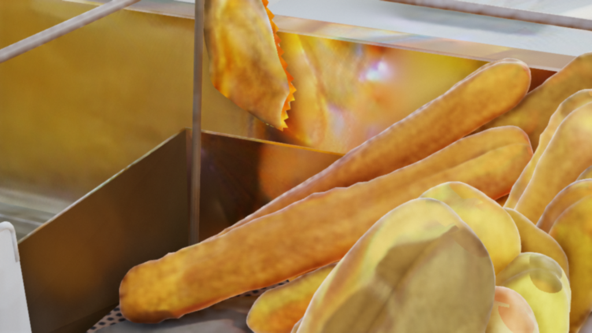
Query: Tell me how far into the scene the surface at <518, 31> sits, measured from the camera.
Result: 59.3 in
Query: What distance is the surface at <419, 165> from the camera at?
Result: 33.2 in
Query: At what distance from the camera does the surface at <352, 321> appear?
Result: 16.7 in
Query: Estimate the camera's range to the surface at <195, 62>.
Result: 36.8 in
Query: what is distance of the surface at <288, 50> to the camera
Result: 37.4 in
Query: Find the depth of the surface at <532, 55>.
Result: 36.0 in
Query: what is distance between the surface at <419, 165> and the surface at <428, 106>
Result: 1.8 in
